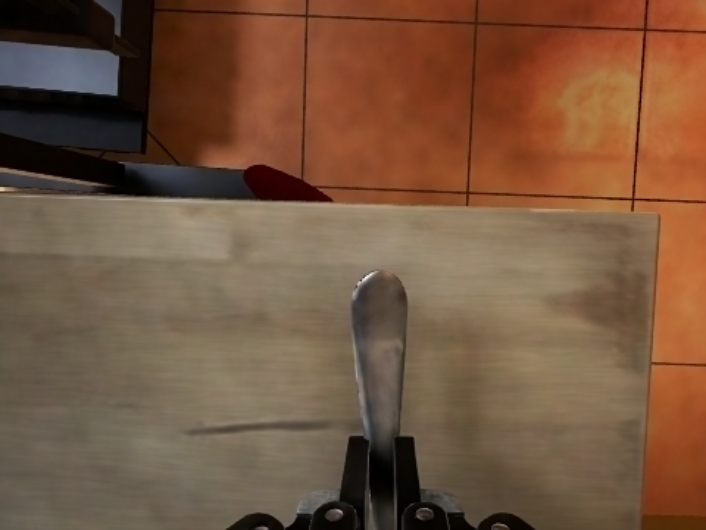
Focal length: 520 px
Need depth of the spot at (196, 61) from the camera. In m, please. 1.146 meters
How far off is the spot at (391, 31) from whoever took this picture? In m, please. 1.112 meters
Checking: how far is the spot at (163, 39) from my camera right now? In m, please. 1.148 meters
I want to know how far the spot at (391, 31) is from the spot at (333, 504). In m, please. 1.129 meters
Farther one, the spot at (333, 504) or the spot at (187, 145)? the spot at (187, 145)
